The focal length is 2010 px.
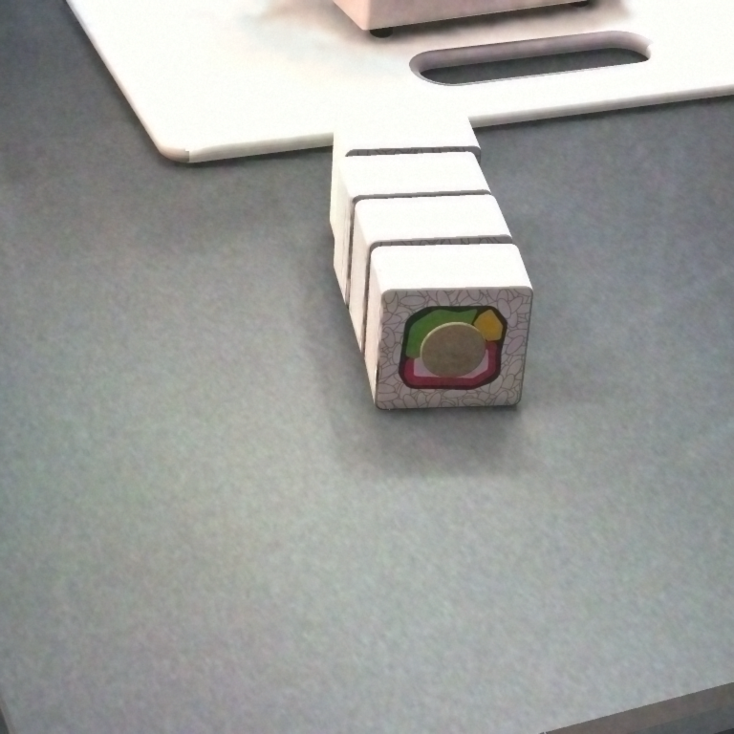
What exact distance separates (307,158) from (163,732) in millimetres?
242

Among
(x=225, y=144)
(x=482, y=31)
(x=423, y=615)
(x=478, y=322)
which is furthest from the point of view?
(x=482, y=31)

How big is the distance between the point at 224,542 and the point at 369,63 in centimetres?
23.5

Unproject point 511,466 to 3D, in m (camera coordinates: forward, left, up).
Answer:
(0.484, -0.035, -0.024)

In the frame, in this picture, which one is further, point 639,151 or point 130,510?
point 639,151

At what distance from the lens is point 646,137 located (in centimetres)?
62.6

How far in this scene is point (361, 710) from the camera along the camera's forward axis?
16.30 inches

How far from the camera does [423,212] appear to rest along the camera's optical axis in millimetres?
509

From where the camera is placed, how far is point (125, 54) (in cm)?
64.0

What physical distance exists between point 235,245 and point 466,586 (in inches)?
6.00

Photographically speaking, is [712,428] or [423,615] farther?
[712,428]

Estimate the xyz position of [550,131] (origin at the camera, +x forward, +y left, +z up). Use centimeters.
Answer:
(62.6, -5.7, 7.3)

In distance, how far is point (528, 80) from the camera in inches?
25.18

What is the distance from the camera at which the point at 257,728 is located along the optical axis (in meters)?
0.408

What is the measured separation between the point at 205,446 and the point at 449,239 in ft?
0.263

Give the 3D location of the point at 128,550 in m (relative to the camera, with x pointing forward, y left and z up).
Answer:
(0.451, 0.054, -0.041)

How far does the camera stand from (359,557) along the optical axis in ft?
1.488

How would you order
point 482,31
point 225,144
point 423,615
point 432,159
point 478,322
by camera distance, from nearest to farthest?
point 423,615
point 478,322
point 432,159
point 225,144
point 482,31

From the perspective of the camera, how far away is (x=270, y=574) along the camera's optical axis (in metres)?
0.447

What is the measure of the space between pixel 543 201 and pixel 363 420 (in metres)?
0.124

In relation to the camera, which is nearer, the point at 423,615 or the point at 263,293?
the point at 423,615

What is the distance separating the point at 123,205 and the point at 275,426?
0.371 ft

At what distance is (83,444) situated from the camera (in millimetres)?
483
